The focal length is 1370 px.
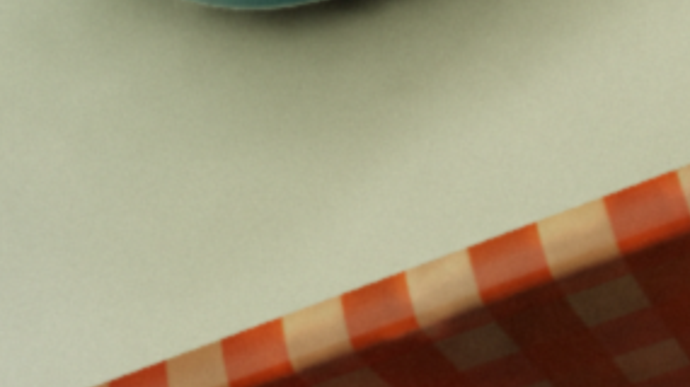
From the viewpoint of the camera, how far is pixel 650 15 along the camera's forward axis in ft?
0.694

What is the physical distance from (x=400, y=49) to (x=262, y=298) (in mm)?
47

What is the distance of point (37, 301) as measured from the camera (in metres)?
0.246

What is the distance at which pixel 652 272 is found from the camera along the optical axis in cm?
9.7

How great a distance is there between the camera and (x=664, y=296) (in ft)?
0.328

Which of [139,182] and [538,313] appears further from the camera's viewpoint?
[139,182]

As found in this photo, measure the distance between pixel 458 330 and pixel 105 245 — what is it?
151 mm

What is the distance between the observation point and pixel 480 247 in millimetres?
100

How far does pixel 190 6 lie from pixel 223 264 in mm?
52

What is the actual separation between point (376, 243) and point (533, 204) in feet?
0.087

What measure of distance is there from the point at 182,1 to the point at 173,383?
155mm

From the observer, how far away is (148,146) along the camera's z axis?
24.6cm

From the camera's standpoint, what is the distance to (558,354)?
0.345ft

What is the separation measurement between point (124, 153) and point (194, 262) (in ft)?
0.091

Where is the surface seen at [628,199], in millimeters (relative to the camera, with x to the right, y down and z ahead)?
(20, 0, 96)

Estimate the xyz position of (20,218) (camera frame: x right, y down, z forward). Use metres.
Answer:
(-0.060, 0.005, 0.254)

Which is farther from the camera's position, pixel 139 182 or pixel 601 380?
pixel 139 182

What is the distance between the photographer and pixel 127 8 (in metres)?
0.259

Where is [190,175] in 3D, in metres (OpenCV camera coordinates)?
(-0.027, -0.003, 0.240)

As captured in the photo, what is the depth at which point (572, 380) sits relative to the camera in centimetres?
10.9

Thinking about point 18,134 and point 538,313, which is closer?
point 538,313
